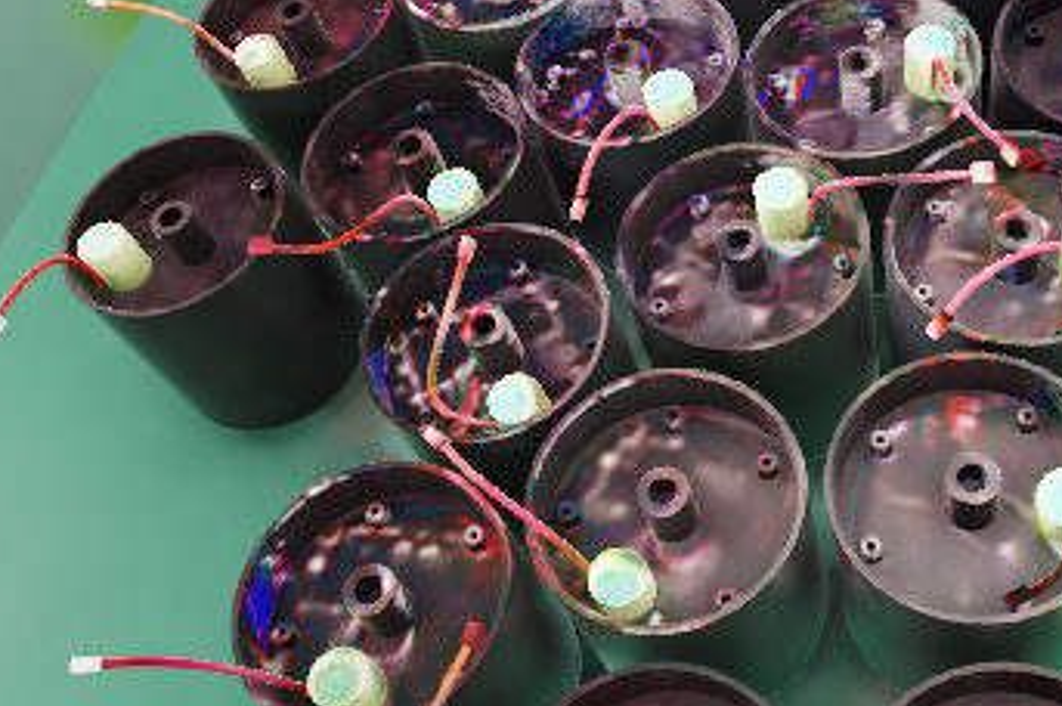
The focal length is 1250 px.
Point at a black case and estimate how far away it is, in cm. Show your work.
Position in the image: (224, 314)
Opposite edges: (158, 375), (249, 139)
Size in the image = √((249 − 158)² + (375 − 139)²) = 253 px
Real size ≈ 8.5 cm
Depth = focal length × real size / size in the image = 1250 × 8.5 / 253 = 42.0 cm
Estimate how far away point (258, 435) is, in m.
0.451
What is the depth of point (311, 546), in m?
0.351
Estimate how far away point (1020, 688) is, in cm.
29.7
